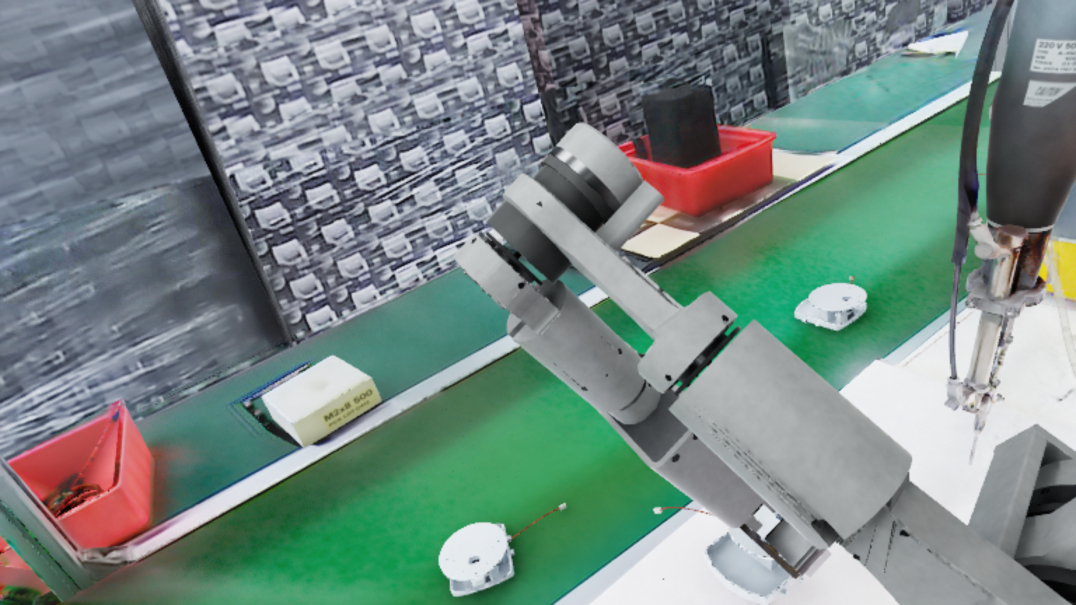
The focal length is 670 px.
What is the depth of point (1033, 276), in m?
0.44
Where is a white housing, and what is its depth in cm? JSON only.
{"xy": [820, 307], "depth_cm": 82.0}
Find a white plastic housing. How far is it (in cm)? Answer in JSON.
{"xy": [471, 558], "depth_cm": 61.6}
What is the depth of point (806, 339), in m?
0.82
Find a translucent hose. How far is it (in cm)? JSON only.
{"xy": [1064, 324], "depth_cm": 66.7}
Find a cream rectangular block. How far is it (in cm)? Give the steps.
Pixel: (325, 385)
Edge pixels: (279, 424), (365, 374)
Size in the image = √((365 - 279)² + (424 - 374)²) = 99 px
Physical size ≈ 13.9 cm
Depth = focal length × physical size / size in the image = 670 × 13.9 / 99 = 94.1 cm
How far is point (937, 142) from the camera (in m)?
1.25
